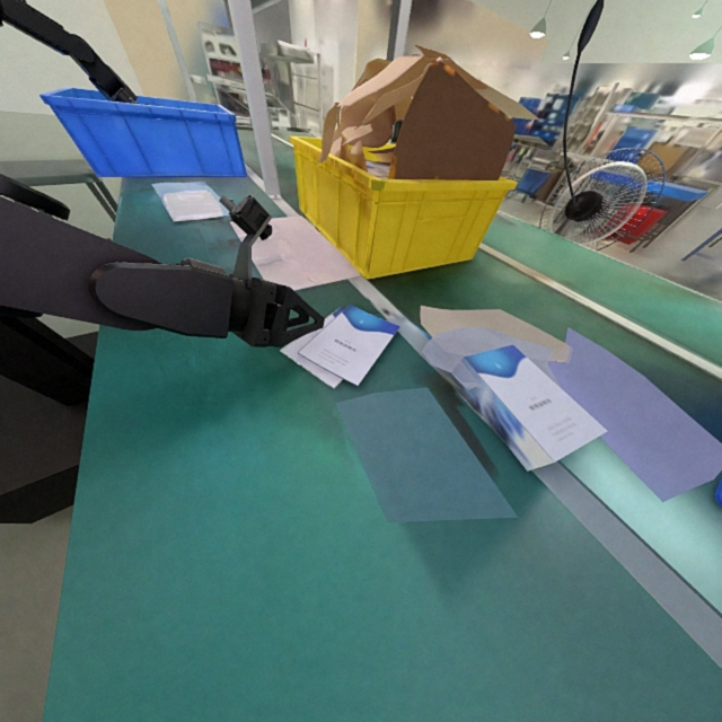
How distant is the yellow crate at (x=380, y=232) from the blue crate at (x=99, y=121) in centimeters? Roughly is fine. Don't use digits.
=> ninety-five centimetres
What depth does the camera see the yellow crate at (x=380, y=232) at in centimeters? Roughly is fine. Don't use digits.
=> thirty-nine centimetres
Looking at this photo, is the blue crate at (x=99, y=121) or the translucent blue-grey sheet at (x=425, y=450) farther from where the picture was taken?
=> the blue crate
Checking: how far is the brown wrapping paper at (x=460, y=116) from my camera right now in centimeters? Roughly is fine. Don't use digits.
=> thirty-one centimetres
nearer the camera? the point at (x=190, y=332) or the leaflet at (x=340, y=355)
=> the point at (x=190, y=332)
